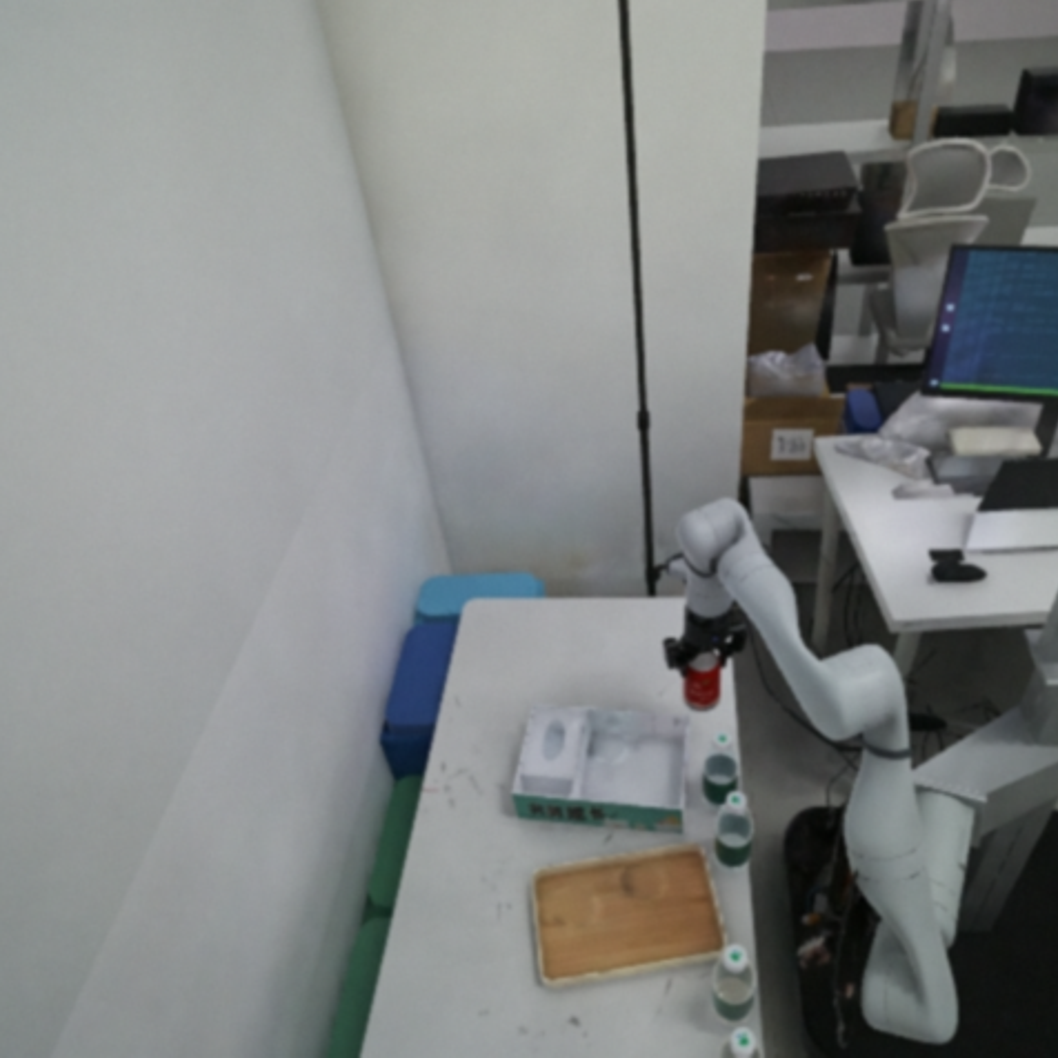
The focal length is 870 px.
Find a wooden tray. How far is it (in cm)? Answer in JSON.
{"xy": [590, 925], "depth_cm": 141.6}
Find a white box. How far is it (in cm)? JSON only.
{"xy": [596, 774], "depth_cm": 162.8}
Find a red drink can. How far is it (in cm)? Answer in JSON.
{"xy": [707, 685], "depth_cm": 151.6}
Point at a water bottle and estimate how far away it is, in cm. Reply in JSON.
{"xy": [734, 1003], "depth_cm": 122.7}
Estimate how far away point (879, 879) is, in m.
1.035
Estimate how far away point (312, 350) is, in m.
1.513
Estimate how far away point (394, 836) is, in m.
1.773
